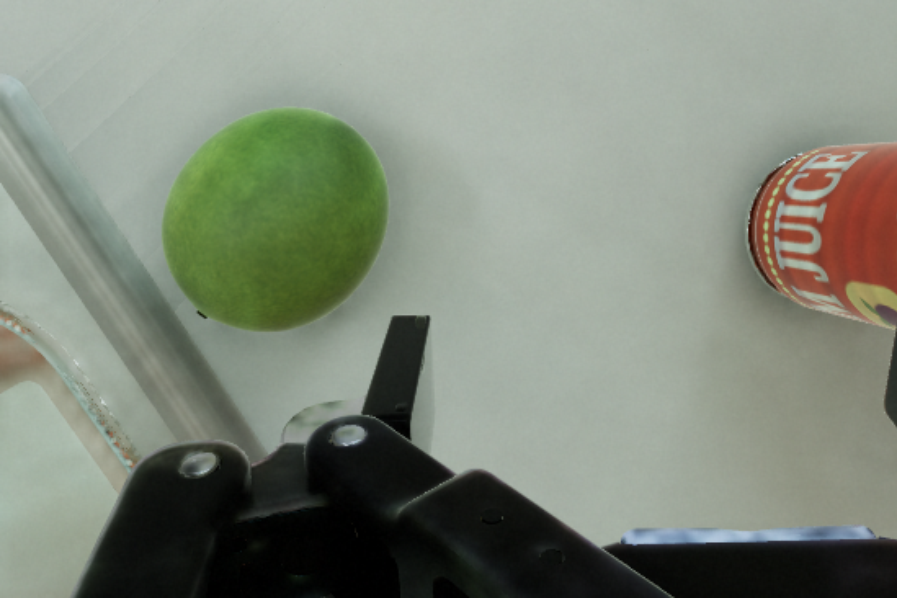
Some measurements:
Q1. Suppose you drive the end effector forward by 11 centimetres. Would you still come up short of the green lime? True or false?
A1. false

Q2. In this wrist-cam shot, is the green lime right of the fingers? True or false?
A2. false

Q3. Which is nearer the fingertip pads, the spot at column 278, row 262 or the spot at column 754, row 280?
A3. spot at column 278, row 262

